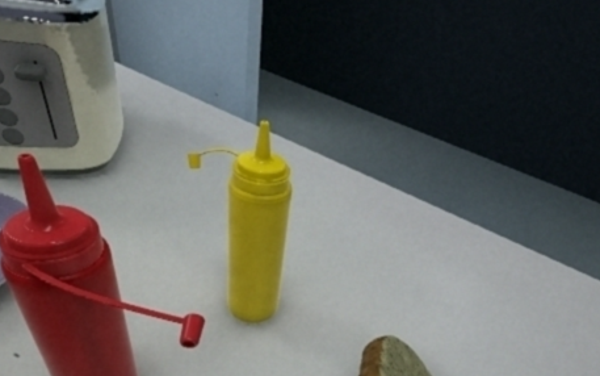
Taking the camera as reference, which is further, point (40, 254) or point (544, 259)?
point (544, 259)

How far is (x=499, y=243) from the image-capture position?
0.529 m

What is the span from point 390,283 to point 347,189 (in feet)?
0.680

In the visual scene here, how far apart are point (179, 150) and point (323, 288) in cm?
34.4

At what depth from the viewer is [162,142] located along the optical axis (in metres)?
0.662

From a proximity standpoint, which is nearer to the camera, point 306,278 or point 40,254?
point 40,254

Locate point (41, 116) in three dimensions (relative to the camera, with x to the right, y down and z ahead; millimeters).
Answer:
(-268, -62, 497)

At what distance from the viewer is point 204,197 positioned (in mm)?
540

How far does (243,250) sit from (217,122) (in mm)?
474

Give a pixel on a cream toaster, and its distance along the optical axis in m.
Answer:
(49, 87), 0.487 m

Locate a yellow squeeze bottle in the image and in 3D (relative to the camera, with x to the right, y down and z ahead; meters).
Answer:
(247, 214), at (-0.034, 0.026, 0.303)

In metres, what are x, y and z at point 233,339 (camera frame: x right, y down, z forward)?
(-0.055, 0.138, 0.341)

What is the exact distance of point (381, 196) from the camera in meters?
0.605

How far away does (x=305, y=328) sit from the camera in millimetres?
360

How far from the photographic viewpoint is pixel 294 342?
13.51 inches

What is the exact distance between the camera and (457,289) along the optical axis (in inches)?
16.97

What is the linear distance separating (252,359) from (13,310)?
200 millimetres

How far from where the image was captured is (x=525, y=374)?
1.085 feet

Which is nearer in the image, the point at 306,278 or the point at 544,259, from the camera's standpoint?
the point at 306,278
